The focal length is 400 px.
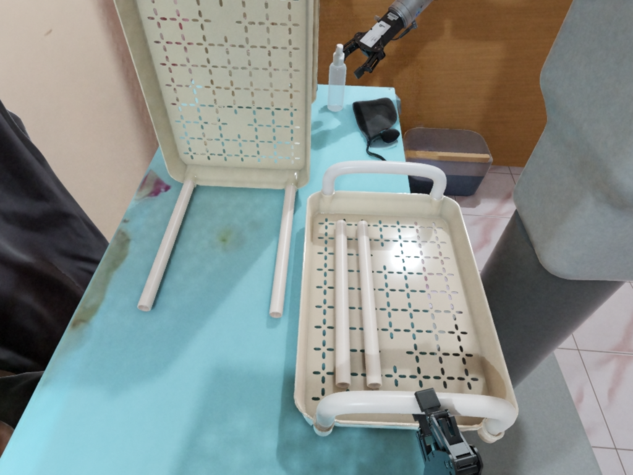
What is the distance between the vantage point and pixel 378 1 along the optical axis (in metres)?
1.50

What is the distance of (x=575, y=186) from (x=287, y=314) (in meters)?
0.40

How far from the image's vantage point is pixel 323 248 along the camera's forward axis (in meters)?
0.67

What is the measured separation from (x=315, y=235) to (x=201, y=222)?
7.95 inches

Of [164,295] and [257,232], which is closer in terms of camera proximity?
[164,295]

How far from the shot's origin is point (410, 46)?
1612 millimetres

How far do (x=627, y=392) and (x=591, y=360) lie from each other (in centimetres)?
12.4

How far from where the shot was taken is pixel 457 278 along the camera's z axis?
24.86 inches

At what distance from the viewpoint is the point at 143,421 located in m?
0.49

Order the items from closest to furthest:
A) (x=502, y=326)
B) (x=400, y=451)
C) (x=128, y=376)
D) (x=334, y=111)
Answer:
(x=400, y=451) → (x=128, y=376) → (x=502, y=326) → (x=334, y=111)

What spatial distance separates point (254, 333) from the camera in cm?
56.8

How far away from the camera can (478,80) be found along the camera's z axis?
5.553 feet

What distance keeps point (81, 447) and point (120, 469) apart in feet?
0.19

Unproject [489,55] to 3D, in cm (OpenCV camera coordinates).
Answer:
(69.4, -72.6, 161.8)

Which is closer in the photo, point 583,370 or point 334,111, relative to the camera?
point 334,111

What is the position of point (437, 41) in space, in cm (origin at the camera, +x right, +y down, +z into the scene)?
(47.5, -77.2, 159.1)

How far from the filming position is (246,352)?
21.59 inches
